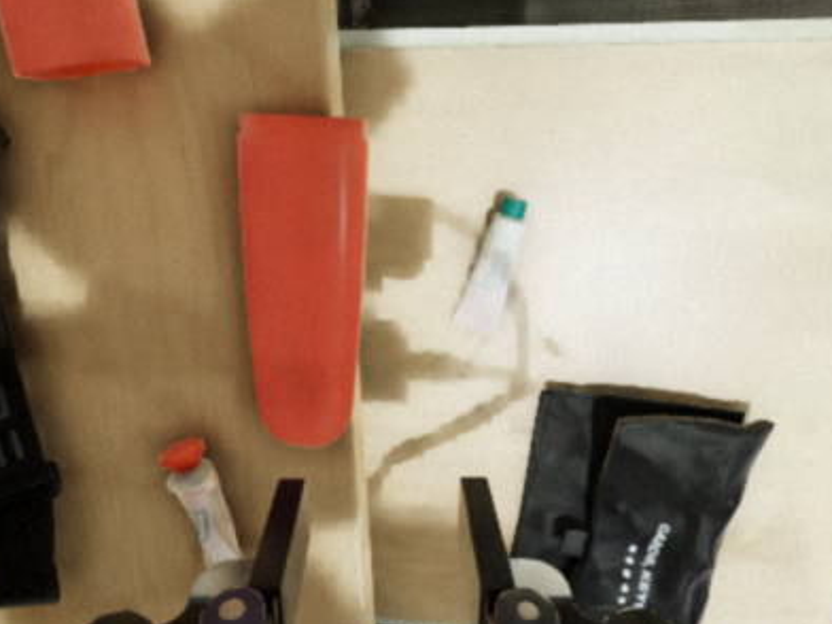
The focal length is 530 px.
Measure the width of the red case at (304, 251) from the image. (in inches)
1.6 in.
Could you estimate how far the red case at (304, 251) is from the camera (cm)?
17.4 cm.
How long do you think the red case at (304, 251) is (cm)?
11.7 cm.
